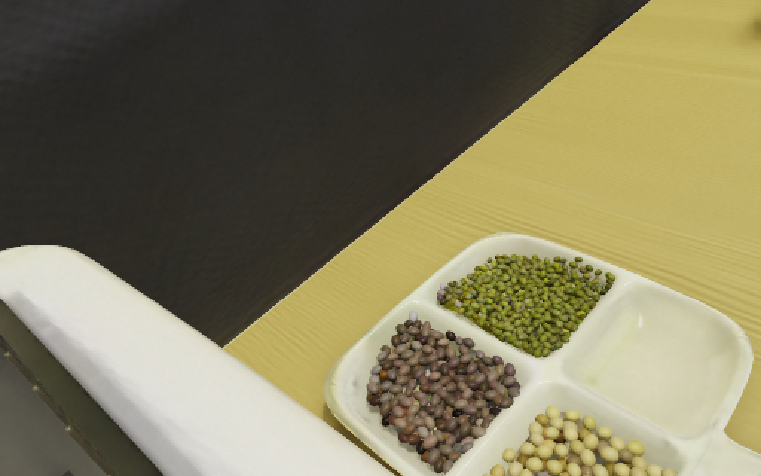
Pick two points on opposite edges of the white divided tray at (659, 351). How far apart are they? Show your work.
Actual size ≈ 19.6 cm
Opposite edges: (341, 354), (753, 354)
Apparent size = 753 − 341 = 412 px
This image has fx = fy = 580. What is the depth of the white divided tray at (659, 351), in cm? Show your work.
Depth = focal length × actual size ÷ apparent size = 580 × 19.6 ÷ 412 = 27.6 cm
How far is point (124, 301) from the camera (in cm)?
13.9
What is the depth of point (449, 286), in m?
0.337
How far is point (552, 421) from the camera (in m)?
0.265
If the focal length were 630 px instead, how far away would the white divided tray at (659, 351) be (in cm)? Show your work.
Depth = focal length × actual size ÷ apparent size = 630 × 19.6 ÷ 412 = 30.0 cm
